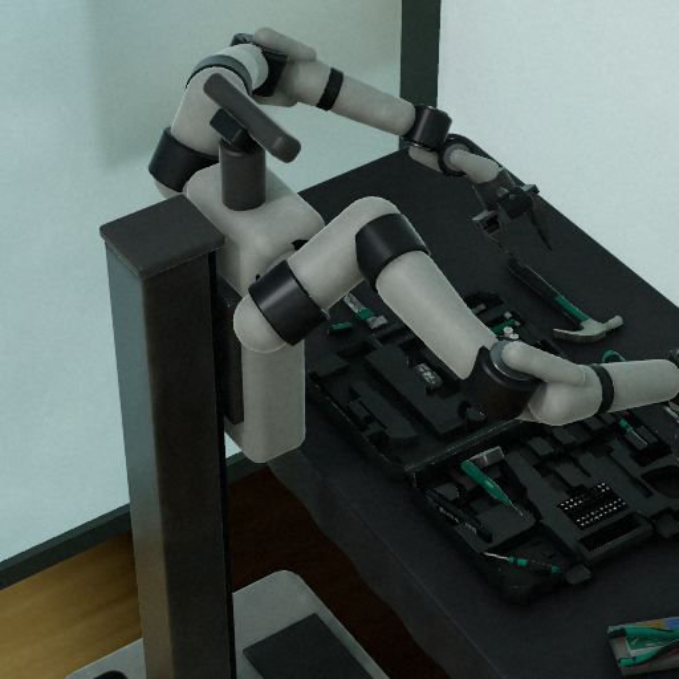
Distance of the green voltage tester pen @ (486, 486) relative to the green handled combination pliers @ (622, 661)? No need to be exact.
1 ft
Report the depth value at the green voltage tester pen @ (486, 486).
(1) 10 ft
(2) 2 ft
(3) 6 ft
(4) 4 ft
(1) 10 ft
What's the depth to pixel (244, 432)?
(1) 1 ft
(2) 5 ft
(3) 2 ft
(4) 9 ft
(4) 9 ft
